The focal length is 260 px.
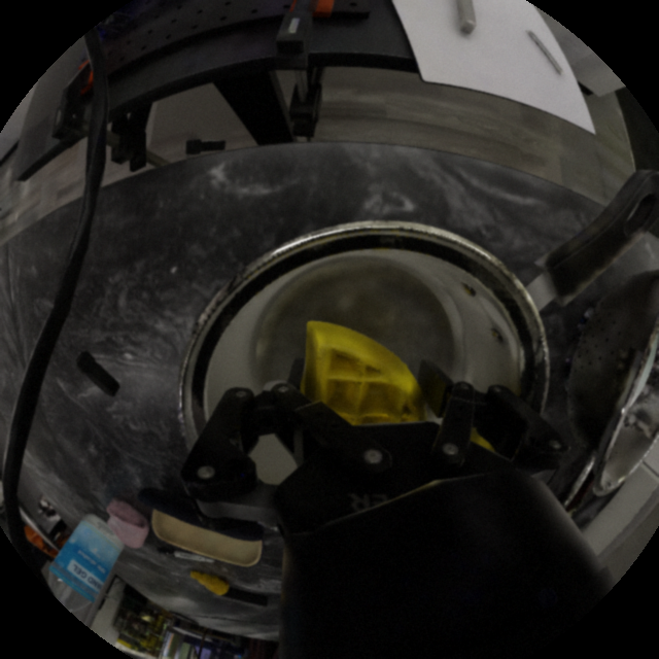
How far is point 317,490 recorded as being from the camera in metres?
0.065

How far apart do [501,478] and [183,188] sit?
23.2cm

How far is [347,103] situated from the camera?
3.195 feet

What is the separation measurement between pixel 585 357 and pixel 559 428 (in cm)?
14.8

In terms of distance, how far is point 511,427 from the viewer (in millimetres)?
96

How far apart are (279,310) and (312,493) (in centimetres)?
13.6

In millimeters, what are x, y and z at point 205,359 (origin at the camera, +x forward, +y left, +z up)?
(100, 51, -12)

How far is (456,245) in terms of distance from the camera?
0.080m

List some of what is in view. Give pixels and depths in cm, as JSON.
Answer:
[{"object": "white board", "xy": [435, 57], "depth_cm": 10.7}]

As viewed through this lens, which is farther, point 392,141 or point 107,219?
point 392,141

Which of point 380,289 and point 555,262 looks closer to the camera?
point 555,262

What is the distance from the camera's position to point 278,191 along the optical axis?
164 mm

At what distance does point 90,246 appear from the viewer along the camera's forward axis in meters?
0.168

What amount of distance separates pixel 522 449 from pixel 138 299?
268 millimetres

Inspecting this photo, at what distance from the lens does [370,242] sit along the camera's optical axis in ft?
0.288

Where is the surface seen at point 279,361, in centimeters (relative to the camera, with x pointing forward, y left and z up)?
(19.4, 3.7, -2.4)

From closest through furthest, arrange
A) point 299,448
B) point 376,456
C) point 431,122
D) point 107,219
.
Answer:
point 376,456 < point 299,448 < point 107,219 < point 431,122

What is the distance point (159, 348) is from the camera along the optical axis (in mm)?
195
